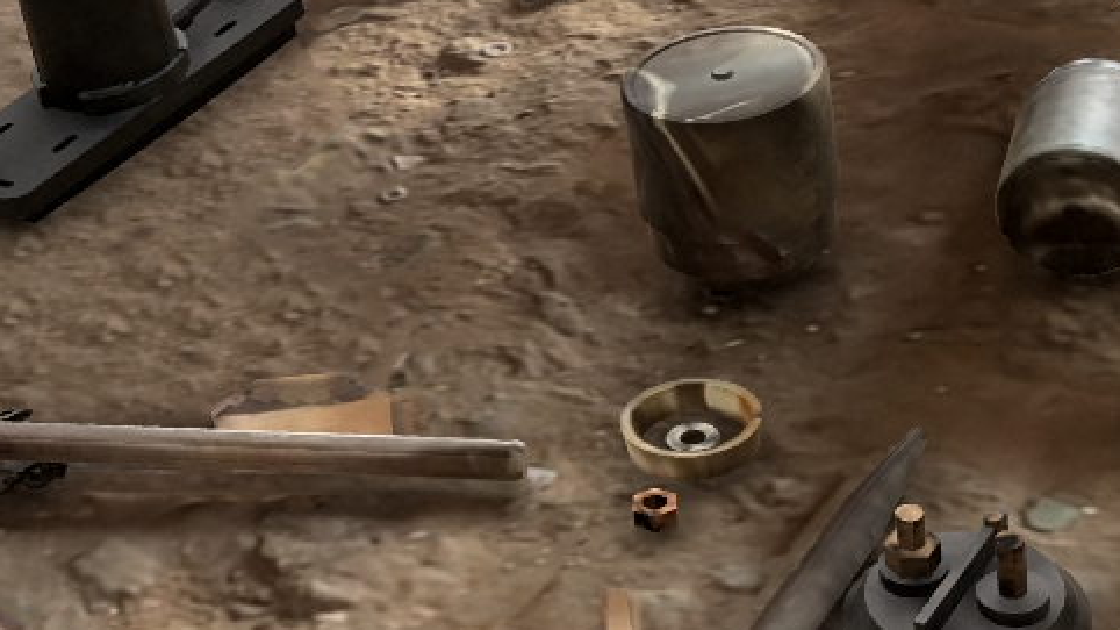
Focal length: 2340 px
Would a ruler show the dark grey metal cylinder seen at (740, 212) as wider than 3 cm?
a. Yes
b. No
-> a
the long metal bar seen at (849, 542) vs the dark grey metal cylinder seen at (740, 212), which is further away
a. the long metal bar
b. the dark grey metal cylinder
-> b
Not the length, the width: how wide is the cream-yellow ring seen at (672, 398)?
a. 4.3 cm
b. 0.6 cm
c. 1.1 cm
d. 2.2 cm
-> a
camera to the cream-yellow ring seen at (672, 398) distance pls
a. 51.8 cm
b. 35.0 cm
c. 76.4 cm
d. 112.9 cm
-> c
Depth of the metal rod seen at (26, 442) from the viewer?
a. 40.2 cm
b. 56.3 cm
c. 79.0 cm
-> c
